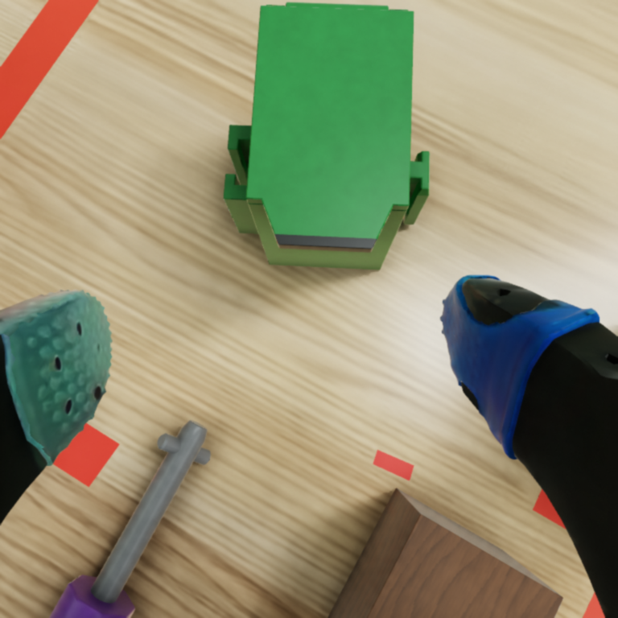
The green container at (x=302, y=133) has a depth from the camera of 16.2 centimeters.
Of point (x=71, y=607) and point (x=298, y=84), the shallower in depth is point (x=298, y=84).
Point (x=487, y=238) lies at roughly 23.5 centimeters from the camera.
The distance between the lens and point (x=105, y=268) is 23.6 centimeters.
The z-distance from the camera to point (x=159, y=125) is 24.6 centimeters.
